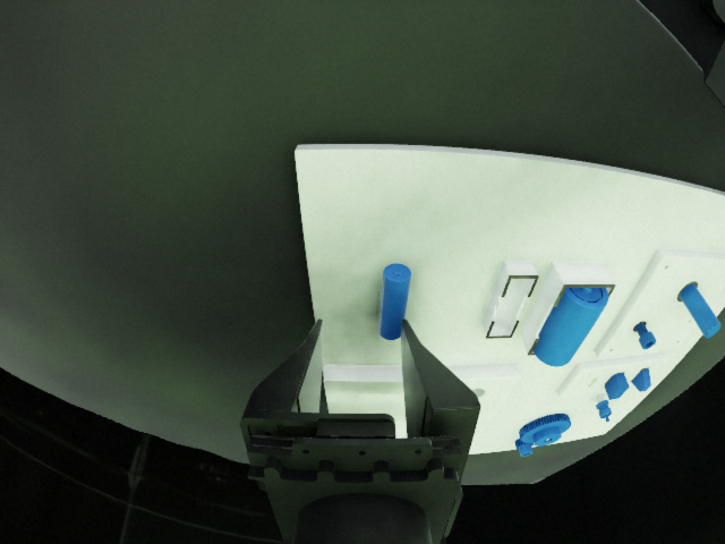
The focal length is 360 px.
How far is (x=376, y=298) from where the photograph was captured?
214mm

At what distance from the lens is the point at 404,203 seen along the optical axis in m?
0.170

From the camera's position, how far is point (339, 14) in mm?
118

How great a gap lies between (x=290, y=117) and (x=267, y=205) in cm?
5.0

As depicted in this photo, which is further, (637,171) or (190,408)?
(190,408)

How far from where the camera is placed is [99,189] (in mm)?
169

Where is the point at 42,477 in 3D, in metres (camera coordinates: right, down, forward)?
(-0.829, 0.533, 0.560)

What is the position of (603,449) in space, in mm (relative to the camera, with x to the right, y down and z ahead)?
(655, 482, 746)

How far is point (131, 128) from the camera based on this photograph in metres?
0.147

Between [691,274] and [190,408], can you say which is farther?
[190,408]

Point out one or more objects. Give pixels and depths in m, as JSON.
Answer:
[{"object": "thin blue rod", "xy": [392, 295], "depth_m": 0.191}, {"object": "small blue block", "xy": [614, 383], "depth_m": 0.267}, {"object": "blue gear wheel", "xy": [554, 425], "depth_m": 0.335}, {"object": "blue peg", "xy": [708, 316], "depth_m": 0.169}, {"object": "large blue cylinder", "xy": [561, 342], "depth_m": 0.195}]

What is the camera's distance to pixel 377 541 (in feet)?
0.322

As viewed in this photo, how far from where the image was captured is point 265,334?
251mm

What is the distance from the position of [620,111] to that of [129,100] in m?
0.242

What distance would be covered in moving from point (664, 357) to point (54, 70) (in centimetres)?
51.3

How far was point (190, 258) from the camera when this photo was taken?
0.670ft

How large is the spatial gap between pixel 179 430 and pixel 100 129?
1.280ft

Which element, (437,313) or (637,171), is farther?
(437,313)
